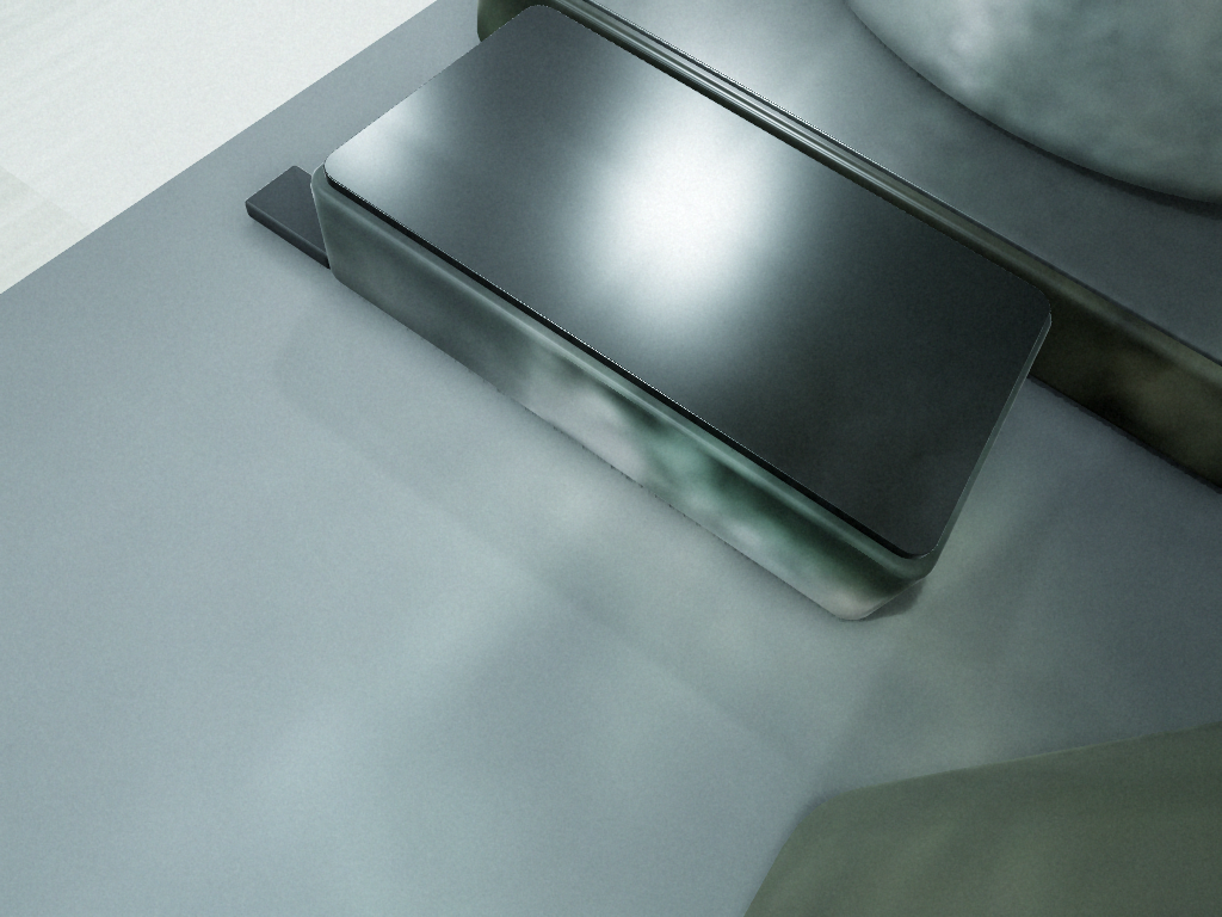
Question: Figure out the length of the black rectangular slab at (569, 198). A rough figure will do.
Answer: My estimate is 11cm.

Question: camera to the rectangular slab at (801, 558) distance pls
A rough figure will do.
Answer: Approximately 12cm.

Question: In this picture, how far from the camera is the black rectangular slab at (569, 198)? A rough figure will do.
Answer: About 13cm from the camera.

